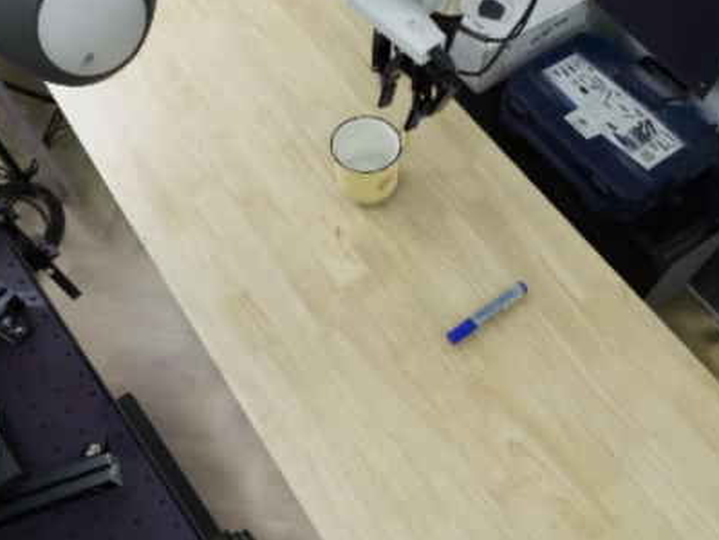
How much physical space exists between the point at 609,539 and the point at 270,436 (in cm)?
41.2

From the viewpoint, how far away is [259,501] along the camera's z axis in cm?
146.2

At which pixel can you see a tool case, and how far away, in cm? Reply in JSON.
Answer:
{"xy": [633, 159], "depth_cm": 128.2}

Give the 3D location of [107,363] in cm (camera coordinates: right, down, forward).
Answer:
(-57.6, 21.8, 161.1)

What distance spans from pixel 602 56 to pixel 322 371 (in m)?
0.940

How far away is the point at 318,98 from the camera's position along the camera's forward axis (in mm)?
1087

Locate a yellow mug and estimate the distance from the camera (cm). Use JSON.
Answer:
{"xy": [376, 148], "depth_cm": 100.5}

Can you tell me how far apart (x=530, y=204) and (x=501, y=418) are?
318mm

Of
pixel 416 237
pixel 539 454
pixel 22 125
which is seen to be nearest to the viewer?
pixel 539 454

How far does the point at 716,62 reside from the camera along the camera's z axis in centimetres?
119.6

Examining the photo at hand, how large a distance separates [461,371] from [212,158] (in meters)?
0.483

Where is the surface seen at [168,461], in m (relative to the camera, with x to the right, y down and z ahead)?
(-0.383, 0.389, 1.410)

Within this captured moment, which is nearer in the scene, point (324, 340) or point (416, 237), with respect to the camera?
point (324, 340)

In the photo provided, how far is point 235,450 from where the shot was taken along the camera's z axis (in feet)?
4.963

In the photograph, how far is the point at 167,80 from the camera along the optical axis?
1.111 meters

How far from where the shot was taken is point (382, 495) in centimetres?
80.4

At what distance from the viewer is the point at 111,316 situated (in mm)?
1667

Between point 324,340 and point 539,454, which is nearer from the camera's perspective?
point 539,454

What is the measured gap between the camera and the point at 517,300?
916 millimetres
